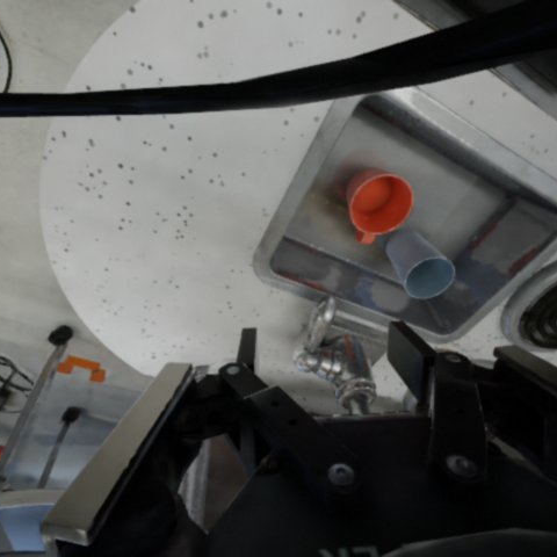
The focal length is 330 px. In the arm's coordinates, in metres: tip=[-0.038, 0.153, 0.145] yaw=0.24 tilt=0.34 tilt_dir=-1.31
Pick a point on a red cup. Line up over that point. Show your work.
Red cup: pixel (374, 190)
Spot straight below the gripper: (290, 202)
Gap right in the image ≈ 0.084 m
Gap up in the image ≈ 0.002 m
Image right, in the arm's axes = (cos(yaw), sin(yaw)) = (cos(0.24), sin(0.24)) = (0.971, 0.238)
Image up, in the arm's axes = (-sin(yaw), cos(yaw)) = (-0.238, 0.971)
Move = gap right × image right + gap up × image up = 0.084 × (0.971, 0.238) + 0.002 × (-0.238, 0.971) = (0.081, 0.022) m
Target = tip + move = (-0.038, 0.153) + (0.081, 0.022) = (0.043, 0.175) m
Distance to move = √(0.081² + 0.022²) = 0.084 m
Lined up to begin with (within 0.02 m)? 0.084 ≥ 0.02, so no
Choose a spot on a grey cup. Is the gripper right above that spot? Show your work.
Grey cup: pixel (422, 279)
Spot straight below the gripper: (290, 202)
Gap right in the image ≈ 0.138 m
Gap up in the image ≈ -0.082 m
Image right, in the arm's axes = (cos(yaw), sin(yaw)) = (cos(0.24), sin(0.24)) = (0.971, 0.238)
Image up, in the arm's axes = (-sin(yaw), cos(yaw)) = (-0.238, 0.971)
Move = gap right × image right + gap up × image up = 0.138 × (0.971, 0.238) + (-0.082) × (-0.238, 0.971) = (0.154, -0.047) m
Target = tip + move = (-0.038, 0.153) + (0.154, -0.047) = (0.116, 0.106) m
Distance to move = √(0.154² + (-0.047)²) = 0.161 m
Lined up (within 0.02 m)? 0.161 ≥ 0.02, so no
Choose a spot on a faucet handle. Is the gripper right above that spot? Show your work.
Faucet handle: pixel (310, 359)
Spot straight below the gripper: (290, 202)
Gap right in the image ≈ 0.009 m
Gap up in the image ≈ -0.106 m
Image right, in the arm's axes = (cos(yaw), sin(yaw)) = (cos(0.24), sin(0.24)) = (0.971, 0.238)
Image up, in the arm's axes = (-sin(yaw), cos(yaw)) = (-0.238, 0.971)
Move = gap right × image right + gap up × image up = 0.009 × (0.971, 0.238) + (-0.106) × (-0.238, 0.971) = (0.034, -0.101) m
Target = tip + move = (-0.038, 0.153) + (0.034, -0.101) = (-0.004, 0.052) m
Distance to move = √(0.034² + (-0.101)²) = 0.107 m
Lined up (within 0.02 m)? 0.107 ≥ 0.02, so no
